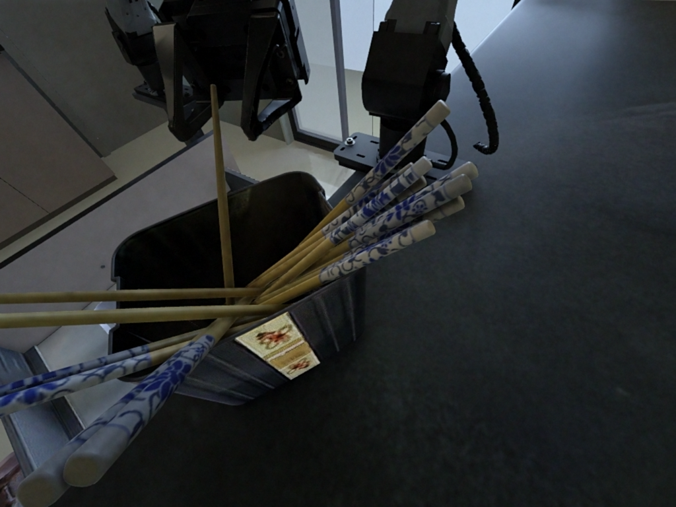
- So how far is the chopstick @ 214,100 from the spot at 7,385? [mm]
- About 181 mm
- What's the z-distance of the spot at 126,236 from the camera? [mm]
- About 551 mm
- What's the depth of the chopstick @ 214,100 in this frame? [mm]
- About 180 mm
- Estimate the distance between the camera and the spot at 394,232. [mm]
- About 129 mm
- Please tell me the depth of the spot at 8,301 as seen from the camera. [mm]
- About 121 mm
- how far away is the spot at 100,249 from the camera in this shot
[mm]
- About 523 mm
- Relative to the camera, is the spot at 189,197 farther off than the spot at 7,385?
- Yes
- I want to know how far the spot at 413,36 is from the camera. [mm]
- About 243 mm
